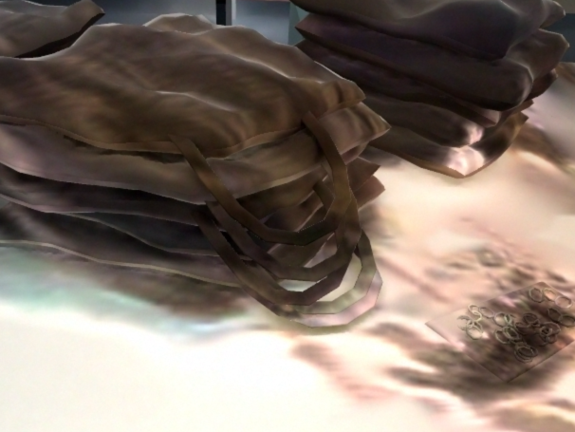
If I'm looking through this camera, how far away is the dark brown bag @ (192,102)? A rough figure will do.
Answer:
approximately 47 centimetres
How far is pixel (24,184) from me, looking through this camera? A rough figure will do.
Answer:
approximately 52 centimetres
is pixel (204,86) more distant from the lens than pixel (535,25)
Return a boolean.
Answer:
false
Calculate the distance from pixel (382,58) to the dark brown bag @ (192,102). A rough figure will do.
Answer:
approximately 33 centimetres
